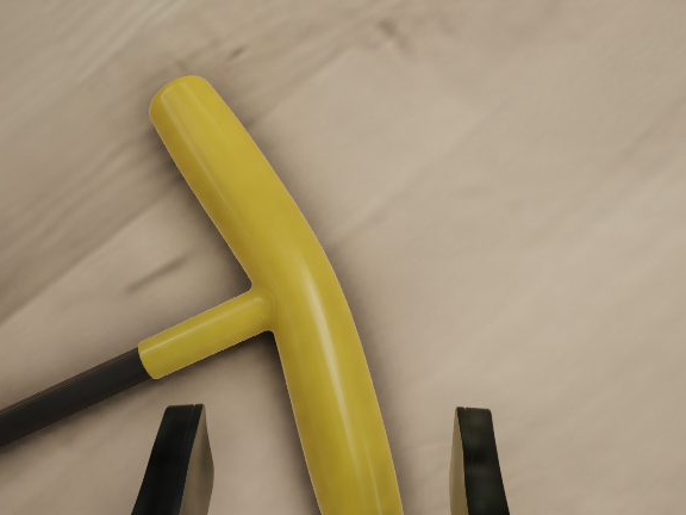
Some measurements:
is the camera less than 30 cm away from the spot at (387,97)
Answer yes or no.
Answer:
Yes.
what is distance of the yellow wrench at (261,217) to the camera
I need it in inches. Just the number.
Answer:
7.5
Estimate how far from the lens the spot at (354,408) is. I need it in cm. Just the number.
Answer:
18.2
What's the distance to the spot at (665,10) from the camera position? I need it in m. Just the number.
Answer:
0.218
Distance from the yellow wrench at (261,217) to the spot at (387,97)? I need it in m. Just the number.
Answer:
0.055
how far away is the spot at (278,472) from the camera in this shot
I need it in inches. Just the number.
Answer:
7.8
